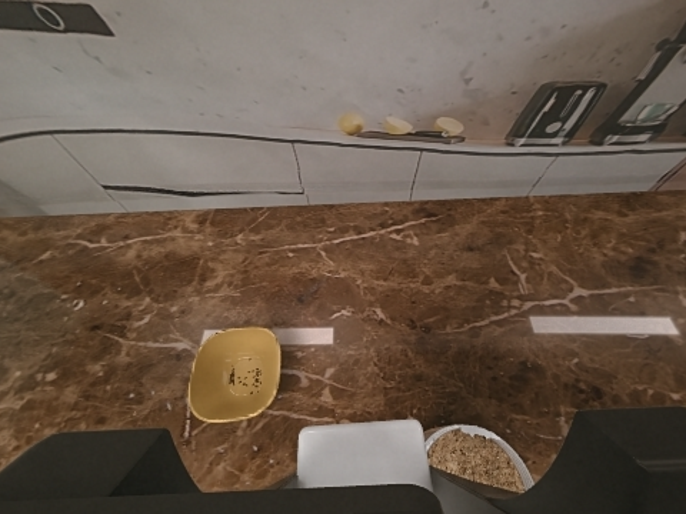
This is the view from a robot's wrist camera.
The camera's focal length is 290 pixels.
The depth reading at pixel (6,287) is 434 mm.
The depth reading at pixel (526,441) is 283 mm.
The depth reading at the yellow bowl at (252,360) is 345 mm.
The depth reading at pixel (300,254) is 426 mm.
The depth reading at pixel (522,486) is 213 mm.
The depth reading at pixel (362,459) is 125 mm.
